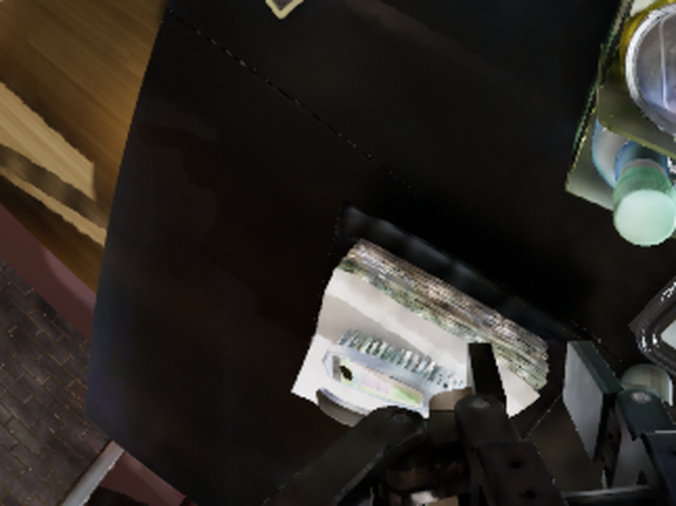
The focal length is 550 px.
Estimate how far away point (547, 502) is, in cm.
8.3
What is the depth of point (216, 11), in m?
0.367
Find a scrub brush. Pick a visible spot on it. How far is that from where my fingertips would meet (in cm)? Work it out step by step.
Where the fingertips would meet: pixel (526, 370), depth ≈ 17.0 cm
Scrub brush: pixel (365, 379), depth ≈ 39.4 cm
Ahead = object depth - fingertip depth = 39.4 - 17.0 = 22.4 cm
Right of the fingertips ≈ -7.4 cm
Down from the fingertips ≈ 3.7 cm
Straight-line distance = √(ahead² + right² + down²) = √(22.4² + (-7.4)² + 3.7²) = 23.9 cm
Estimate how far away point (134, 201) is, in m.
0.524
